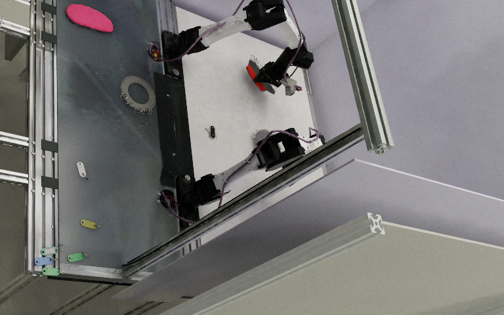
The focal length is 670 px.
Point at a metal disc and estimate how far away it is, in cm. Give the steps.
Pixel: (151, 94)
Endpoints: (120, 84), (154, 103)
Size in the image = √((154 − 120)² + (103 − 84)²) = 39 px
Real size ≈ 13.9 cm
Depth = focal length × real size / size in the image = 670 × 13.9 / 39 = 238.8 cm
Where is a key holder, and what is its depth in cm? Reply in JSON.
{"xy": [251, 67], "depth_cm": 273.4}
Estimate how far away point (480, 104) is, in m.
2.384
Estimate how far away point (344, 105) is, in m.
2.895
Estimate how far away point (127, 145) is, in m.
2.208
